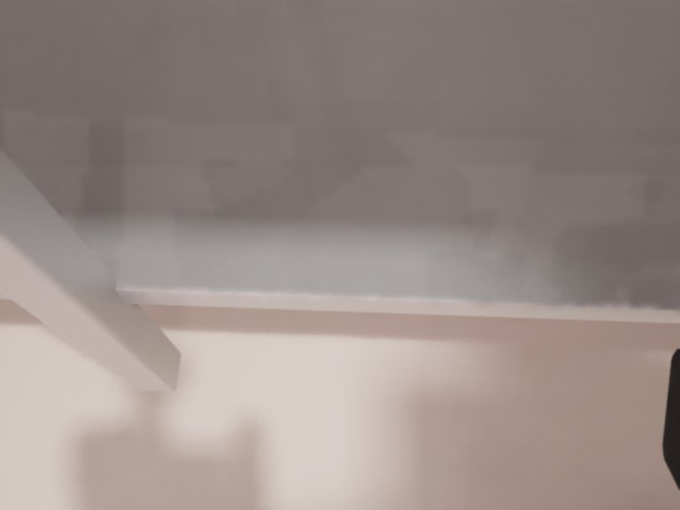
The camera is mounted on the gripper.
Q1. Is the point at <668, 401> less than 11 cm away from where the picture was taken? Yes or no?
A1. yes

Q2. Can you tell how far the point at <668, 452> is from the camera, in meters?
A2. 0.083 m

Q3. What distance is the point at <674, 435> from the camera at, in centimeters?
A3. 8.2 cm

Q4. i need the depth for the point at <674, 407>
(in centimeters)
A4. 8.2 cm

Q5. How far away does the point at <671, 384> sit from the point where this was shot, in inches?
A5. 3.2 in

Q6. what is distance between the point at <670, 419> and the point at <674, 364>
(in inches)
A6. 0.3 in

